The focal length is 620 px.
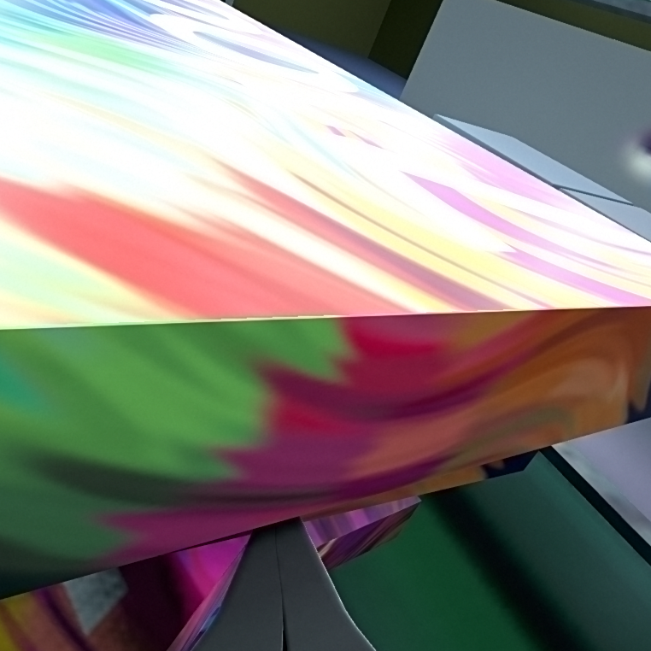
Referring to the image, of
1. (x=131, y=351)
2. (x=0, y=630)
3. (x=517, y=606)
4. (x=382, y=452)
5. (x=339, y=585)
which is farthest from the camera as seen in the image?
(x=517, y=606)

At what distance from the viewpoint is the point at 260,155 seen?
0.105 meters

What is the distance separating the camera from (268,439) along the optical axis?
7.3 centimetres

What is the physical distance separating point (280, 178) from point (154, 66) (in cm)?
5.7

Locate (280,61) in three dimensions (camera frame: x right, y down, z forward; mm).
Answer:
(-15, -88, 207)

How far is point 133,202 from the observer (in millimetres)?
70

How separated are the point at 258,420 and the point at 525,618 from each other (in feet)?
1.930

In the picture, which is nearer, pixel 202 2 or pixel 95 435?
pixel 95 435

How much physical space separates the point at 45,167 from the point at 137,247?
1.8cm

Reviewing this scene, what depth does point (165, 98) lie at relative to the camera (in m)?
0.114

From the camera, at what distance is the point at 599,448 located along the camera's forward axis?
2.851ft

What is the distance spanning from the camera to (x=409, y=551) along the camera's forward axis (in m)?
0.581

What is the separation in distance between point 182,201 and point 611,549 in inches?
29.78

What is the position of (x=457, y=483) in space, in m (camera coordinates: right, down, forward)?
(0.035, 0.043, 0.172)

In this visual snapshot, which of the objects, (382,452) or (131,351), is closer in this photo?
(131,351)

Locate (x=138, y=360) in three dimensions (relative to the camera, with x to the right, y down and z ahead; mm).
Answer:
(-16, 3, 53)

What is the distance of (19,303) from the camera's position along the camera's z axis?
46 millimetres

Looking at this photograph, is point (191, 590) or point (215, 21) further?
point (215, 21)

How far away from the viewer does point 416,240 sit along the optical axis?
0.098m

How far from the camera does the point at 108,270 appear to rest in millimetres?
56

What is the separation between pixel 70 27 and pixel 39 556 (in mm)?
120

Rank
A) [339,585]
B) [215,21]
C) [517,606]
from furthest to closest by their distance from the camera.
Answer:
[517,606]
[339,585]
[215,21]
